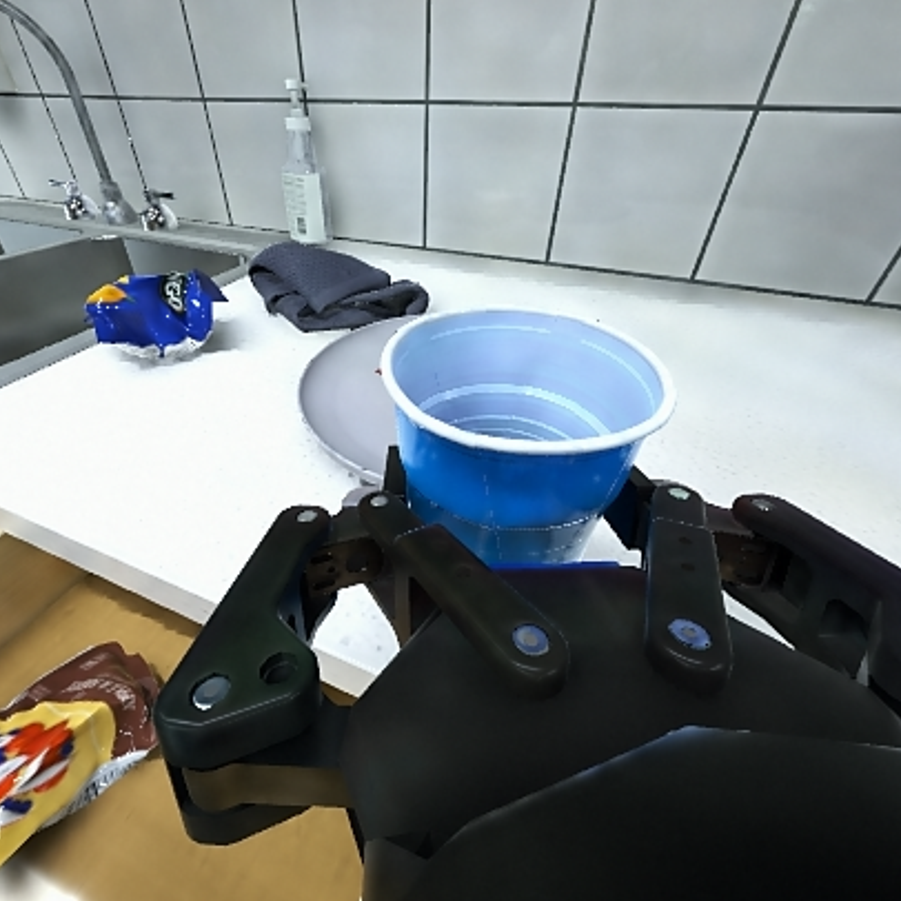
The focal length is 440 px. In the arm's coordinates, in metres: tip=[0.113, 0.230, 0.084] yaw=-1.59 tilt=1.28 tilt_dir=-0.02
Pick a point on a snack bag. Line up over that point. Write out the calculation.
Snack bag: at (36, 744)
Where the gripper would land: (478, 560)
Error right in the image ≈ -0.266 m
Error up in the image ≈ -0.022 m
Image right, in the arm's axes = (cos(yaw), sin(yaw)) = (cos(-1.59), sin(-1.59)) = (-0.019, -1.000)
Image up, in the arm's axes = (-sin(yaw), cos(yaw)) = (1.000, -0.019)
Move = error right · image right + error up · image up = -0.266 · (-0.019, -1.000) + (-0.022) · (1.000, -0.019) = (-0.017, 0.266) m
Goal = tip + move = (0.113, 0.230) + (-0.017, 0.266) = (0.096, 0.496) m
Distance to move = √((-0.017)² + 0.266²) = 0.267 m
Lined up already (within 0.02 m)? 0.267 ≥ 0.02, so no
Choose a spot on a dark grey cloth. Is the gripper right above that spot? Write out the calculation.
Dark grey cloth: at (282, 260)
Where the gripper would land: (478, 560)
Error right in the image ≈ -0.172 m
Error up in the image ≈ 0.371 m
Image right, in the arm's axes = (cos(yaw), sin(yaw)) = (cos(-1.59), sin(-1.59)) = (-0.019, -1.000)
Image up, in the arm's axes = (-sin(yaw), cos(yaw)) = (1.000, -0.019)
Move = error right · image right + error up · image up = -0.172 · (-0.019, -1.000) + 0.371 · (1.000, -0.019) = (0.374, 0.165) m
Goal = tip + move = (0.113, 0.230) + (0.374, 0.165) = (0.487, 0.395) m
Distance to move = √(0.374² + 0.165²) = 0.409 m
Lined up (within 0.02 m)? 0.409 ≥ 0.02, so no
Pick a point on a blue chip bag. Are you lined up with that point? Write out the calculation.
Blue chip bag: at (171, 318)
Where the gripper would land: (478, 560)
Error right in the image ≈ -0.255 m
Error up in the image ≈ 0.263 m
Image right, in the arm's axes = (cos(yaw), sin(yaw)) = (cos(-1.59), sin(-1.59)) = (-0.019, -1.000)
Image up, in the arm's axes = (-sin(yaw), cos(yaw)) = (1.000, -0.019)
Move = error right · image right + error up · image up = -0.255 · (-0.019, -1.000) + 0.263 · (1.000, -0.019) = (0.268, 0.250) m
Goal = tip + move = (0.113, 0.230) + (0.268, 0.250) = (0.381, 0.480) m
Distance to move = √(0.268² + 0.250²) = 0.367 m
Lined up (within 0.02 m)? 0.367 ≥ 0.02, so no
